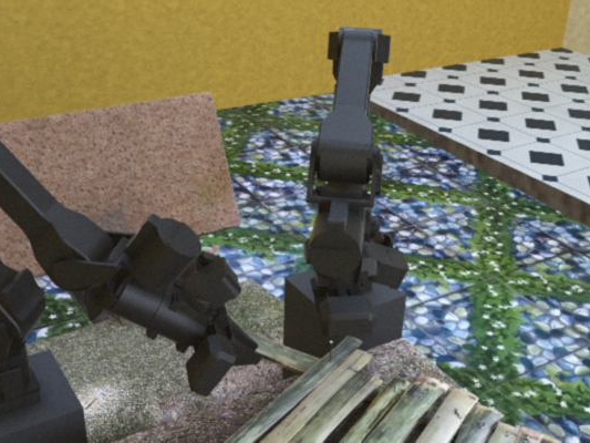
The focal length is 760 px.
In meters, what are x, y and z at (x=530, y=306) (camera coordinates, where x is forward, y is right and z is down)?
(2.274, 0.706, 0.254)

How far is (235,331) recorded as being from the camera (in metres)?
0.956

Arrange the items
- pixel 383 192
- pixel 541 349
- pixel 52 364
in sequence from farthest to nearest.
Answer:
pixel 383 192
pixel 541 349
pixel 52 364

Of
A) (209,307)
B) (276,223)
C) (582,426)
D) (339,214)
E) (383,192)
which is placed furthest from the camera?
(383,192)

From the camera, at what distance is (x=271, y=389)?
0.995m

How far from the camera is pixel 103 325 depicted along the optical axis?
1496 millimetres

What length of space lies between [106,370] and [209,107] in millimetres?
587

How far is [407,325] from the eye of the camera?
2156mm

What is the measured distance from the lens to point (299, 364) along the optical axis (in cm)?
102.4

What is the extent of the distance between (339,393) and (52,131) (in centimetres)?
81.4

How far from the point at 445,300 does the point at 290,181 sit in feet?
3.013

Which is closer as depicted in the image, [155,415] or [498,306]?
[155,415]

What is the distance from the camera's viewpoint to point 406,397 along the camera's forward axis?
0.953 m

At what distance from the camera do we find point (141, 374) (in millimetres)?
1327

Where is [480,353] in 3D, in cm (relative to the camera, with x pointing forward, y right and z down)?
(205.1, 50.2, 35.7)

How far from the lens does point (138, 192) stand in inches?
60.54

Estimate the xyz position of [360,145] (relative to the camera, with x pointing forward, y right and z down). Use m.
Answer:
(0.842, 0.072, -0.084)

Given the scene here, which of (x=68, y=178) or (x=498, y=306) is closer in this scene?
(x=68, y=178)

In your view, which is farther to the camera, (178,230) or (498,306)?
(498,306)

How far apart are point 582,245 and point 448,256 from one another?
50.4cm

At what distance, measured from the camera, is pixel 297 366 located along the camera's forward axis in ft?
3.355

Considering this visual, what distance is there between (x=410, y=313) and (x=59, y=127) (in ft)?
3.831

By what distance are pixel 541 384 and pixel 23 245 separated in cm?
130.3
